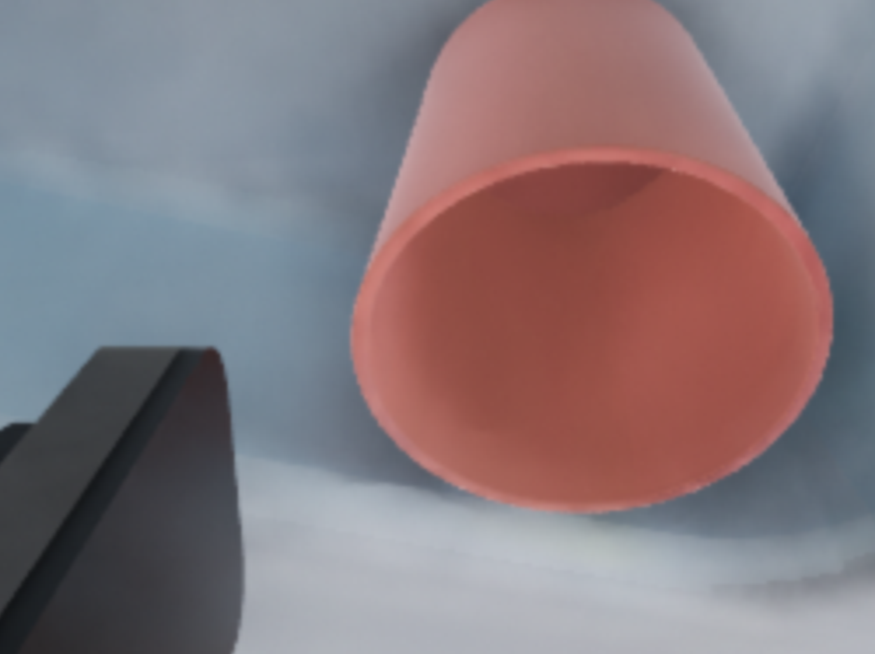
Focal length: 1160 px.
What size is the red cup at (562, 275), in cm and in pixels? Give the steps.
Actual size ≈ 5.1 cm
Endpoints: (437, 63), (689, 492)
Apparent size = √((689 - 437)² + (492 - 63)²) = 498 px
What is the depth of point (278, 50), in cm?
13.8
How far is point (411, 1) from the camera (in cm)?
13.4
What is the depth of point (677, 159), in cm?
9.2
